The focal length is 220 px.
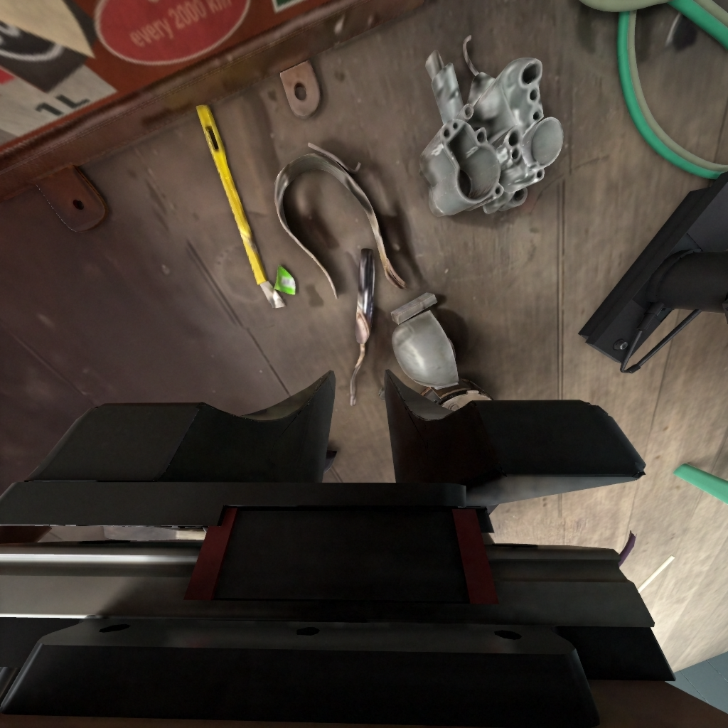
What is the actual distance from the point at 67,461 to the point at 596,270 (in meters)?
0.439

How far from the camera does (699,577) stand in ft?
2.614

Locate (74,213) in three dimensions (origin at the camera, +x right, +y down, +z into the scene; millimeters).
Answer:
(-243, -126, 185)

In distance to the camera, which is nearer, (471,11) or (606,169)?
(471,11)

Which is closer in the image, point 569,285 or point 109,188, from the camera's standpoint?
point 109,188

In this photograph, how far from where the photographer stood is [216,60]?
0.489 ft

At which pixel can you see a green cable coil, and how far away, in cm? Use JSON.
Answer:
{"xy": [705, 168], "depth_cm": 24.7}

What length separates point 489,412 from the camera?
1.24 inches

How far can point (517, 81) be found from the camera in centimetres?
15.0

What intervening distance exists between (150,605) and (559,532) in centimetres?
78.6

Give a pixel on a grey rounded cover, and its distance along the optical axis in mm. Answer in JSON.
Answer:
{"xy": [416, 356], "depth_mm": 233}

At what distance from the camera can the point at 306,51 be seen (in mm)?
168

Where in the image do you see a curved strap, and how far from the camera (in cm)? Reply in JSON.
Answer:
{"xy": [290, 173], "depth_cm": 18.7}

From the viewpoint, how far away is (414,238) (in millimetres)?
234

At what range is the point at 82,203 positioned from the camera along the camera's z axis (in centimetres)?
18.6

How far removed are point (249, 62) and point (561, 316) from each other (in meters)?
0.407

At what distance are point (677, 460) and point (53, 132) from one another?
1018mm

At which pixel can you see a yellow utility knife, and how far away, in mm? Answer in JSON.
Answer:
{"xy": [241, 222], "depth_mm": 203}

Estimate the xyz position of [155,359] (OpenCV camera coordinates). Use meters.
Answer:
(-0.230, -0.005, 0.242)

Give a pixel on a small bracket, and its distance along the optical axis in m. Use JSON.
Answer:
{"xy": [297, 73], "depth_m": 0.173}

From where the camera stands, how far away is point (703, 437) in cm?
45.8

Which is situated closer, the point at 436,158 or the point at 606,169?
the point at 436,158
